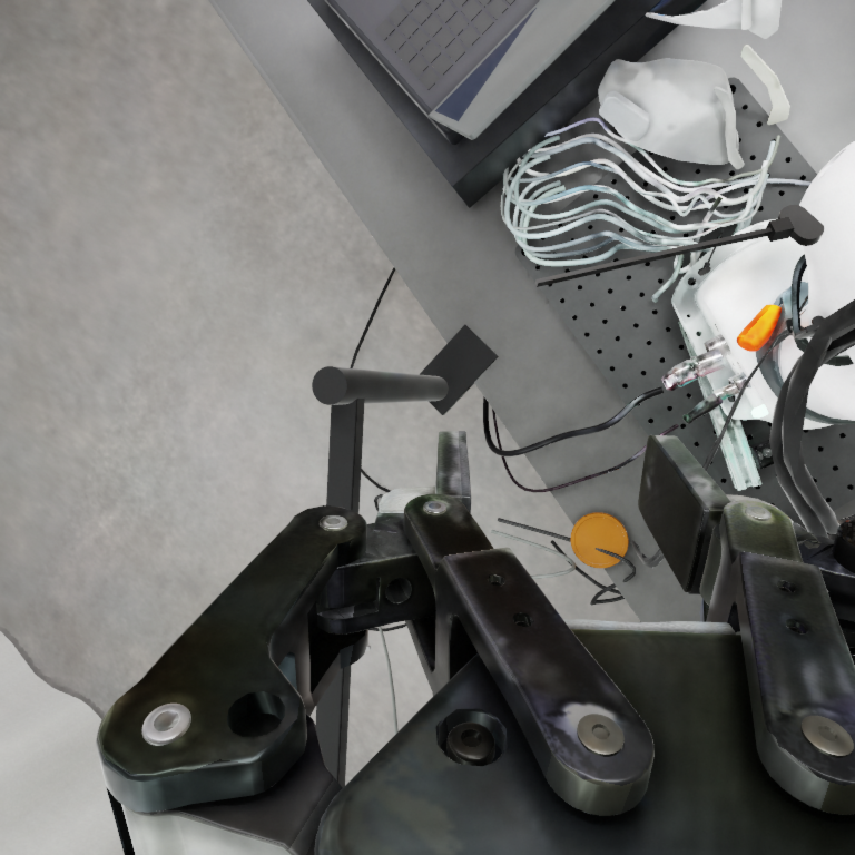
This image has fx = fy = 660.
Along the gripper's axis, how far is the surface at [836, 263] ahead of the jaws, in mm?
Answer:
223 millimeters
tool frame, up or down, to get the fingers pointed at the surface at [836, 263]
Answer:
up
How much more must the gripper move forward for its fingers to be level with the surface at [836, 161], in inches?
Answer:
9.7 inches
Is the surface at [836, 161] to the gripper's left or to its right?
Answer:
right
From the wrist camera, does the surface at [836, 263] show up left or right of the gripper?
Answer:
right
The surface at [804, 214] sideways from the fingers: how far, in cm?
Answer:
6.1 centimeters right
